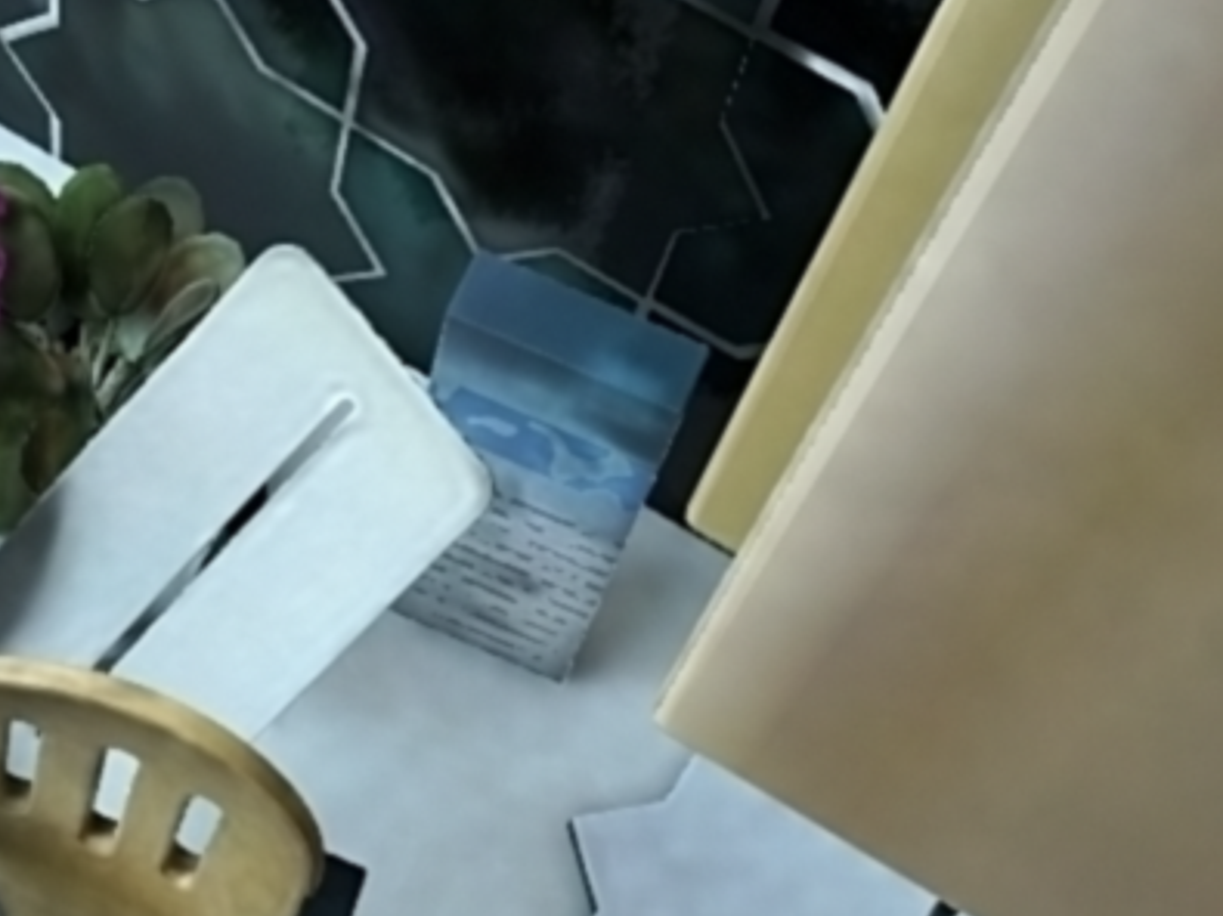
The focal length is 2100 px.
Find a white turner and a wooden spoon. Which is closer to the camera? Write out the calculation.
White turner: at (66, 614), depth ≈ 43.3 cm
Wooden spoon: at (60, 908), depth ≈ 33.4 cm
Compare the depths: 33.4 < 43.3
Answer: wooden spoon
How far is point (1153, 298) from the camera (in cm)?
12.7
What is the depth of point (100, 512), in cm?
42.3
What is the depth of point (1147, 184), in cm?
12.1
